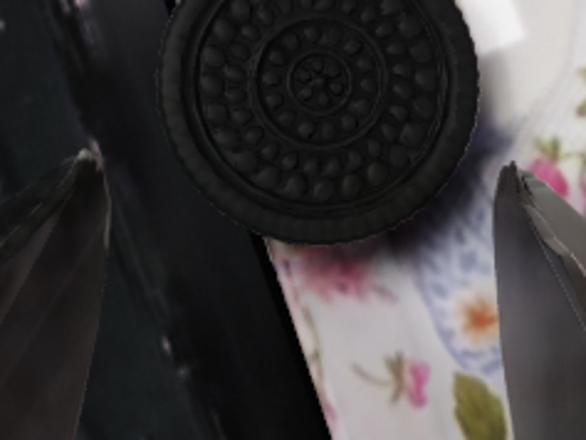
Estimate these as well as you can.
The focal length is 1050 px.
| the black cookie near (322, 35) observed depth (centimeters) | 15 |
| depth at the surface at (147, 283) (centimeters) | 19 |
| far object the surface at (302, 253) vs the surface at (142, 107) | surface at (142, 107) |
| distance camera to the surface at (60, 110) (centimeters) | 19 |
